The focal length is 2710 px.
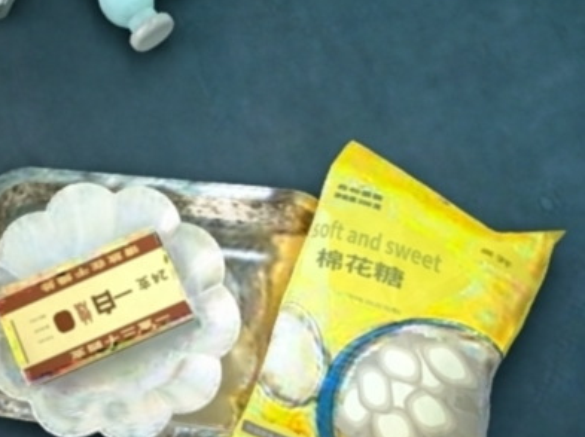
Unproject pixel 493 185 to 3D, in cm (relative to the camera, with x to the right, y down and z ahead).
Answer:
(14.0, -2.3, 188.3)

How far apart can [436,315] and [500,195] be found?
5.29 inches

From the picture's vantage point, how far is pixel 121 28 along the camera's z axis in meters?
1.906

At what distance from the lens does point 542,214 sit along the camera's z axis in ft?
6.158

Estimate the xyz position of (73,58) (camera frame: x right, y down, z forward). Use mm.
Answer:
(-153, -112, 1896)

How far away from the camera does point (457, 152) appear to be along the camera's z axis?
1.889 m

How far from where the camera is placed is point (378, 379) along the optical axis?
1.762 metres

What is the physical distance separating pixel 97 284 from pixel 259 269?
11.5cm

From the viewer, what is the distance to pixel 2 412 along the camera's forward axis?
1.780 meters

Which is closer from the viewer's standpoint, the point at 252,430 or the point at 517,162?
the point at 252,430

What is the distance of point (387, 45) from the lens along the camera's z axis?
6.282ft

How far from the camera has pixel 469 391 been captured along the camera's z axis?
1.780m

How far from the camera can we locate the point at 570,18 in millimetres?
1931

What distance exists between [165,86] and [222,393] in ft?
0.745

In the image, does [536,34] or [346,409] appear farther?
[536,34]

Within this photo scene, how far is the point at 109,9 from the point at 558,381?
40.3 centimetres

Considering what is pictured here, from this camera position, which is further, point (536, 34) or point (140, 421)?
point (536, 34)
